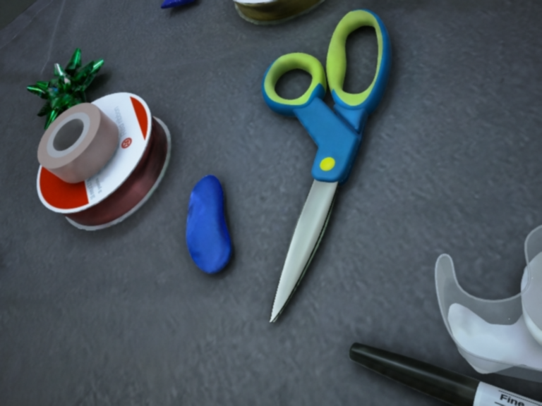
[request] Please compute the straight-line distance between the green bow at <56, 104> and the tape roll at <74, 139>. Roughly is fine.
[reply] around 3 inches
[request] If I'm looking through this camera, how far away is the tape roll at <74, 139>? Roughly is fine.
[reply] around 14 inches
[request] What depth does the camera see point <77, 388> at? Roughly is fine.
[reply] around 11 inches
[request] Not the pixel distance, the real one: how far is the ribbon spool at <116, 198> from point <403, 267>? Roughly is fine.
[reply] around 7 inches
